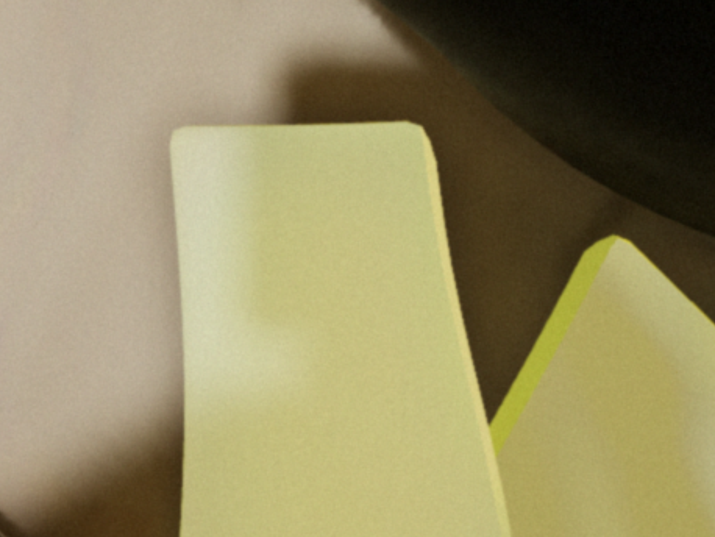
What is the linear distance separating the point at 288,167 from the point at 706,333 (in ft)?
0.14

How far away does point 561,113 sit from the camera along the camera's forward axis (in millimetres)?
89

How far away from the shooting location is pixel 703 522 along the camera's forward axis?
0.11 meters

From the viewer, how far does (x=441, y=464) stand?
0.10 meters

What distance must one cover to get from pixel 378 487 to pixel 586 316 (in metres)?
0.03

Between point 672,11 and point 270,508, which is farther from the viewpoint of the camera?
point 270,508

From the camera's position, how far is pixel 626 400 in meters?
0.11

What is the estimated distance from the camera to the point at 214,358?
0.10m

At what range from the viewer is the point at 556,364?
10.6cm

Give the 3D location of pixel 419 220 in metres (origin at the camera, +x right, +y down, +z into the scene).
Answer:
(0.005, -0.004, 0.098)

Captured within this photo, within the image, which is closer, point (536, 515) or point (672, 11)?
point (672, 11)

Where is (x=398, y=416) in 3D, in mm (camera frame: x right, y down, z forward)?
(3, 12, 96)

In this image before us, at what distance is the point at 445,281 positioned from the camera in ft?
0.32

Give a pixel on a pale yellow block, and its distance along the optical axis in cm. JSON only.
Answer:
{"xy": [373, 519], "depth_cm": 9.5}

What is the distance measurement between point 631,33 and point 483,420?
0.04 m

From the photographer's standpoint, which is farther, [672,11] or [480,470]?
[480,470]

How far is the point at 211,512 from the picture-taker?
9.6cm
